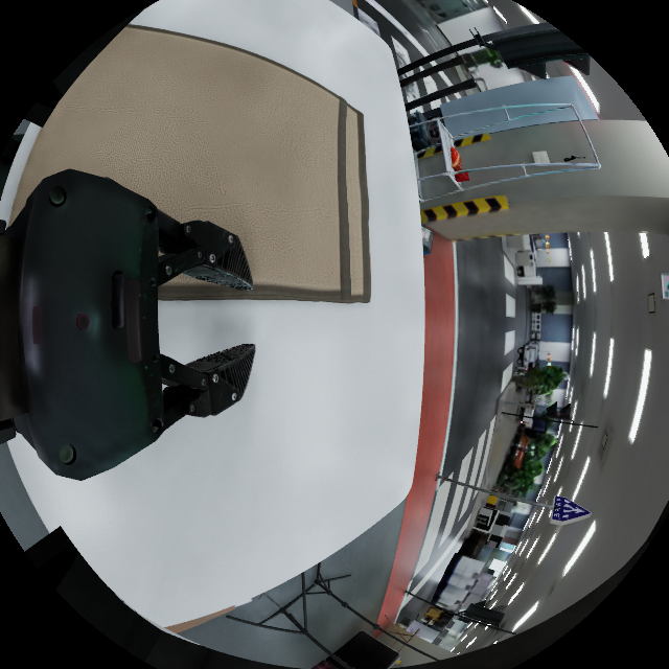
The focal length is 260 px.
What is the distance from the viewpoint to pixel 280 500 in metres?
0.265

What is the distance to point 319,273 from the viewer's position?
0.935ft

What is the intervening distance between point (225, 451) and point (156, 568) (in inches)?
6.98

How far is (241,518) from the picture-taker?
229 mm

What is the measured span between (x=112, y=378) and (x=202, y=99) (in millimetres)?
284

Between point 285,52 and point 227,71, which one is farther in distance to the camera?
point 285,52

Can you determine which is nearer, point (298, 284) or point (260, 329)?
point (260, 329)

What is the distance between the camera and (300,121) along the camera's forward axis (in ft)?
0.810

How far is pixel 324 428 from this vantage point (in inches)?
12.12

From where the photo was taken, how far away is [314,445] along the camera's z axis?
29.8 centimetres

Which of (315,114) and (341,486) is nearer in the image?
(315,114)

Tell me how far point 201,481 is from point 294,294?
0.212 metres

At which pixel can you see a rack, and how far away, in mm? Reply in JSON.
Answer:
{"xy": [447, 165], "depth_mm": 1461}

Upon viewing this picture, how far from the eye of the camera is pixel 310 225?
0.272 metres

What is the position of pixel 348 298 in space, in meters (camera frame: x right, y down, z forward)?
(0.017, -0.044, 0.318)

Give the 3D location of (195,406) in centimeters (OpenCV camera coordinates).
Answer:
(-6.6, 3.4, 11.0)

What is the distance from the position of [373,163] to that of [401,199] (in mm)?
85

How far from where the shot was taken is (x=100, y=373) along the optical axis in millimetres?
48
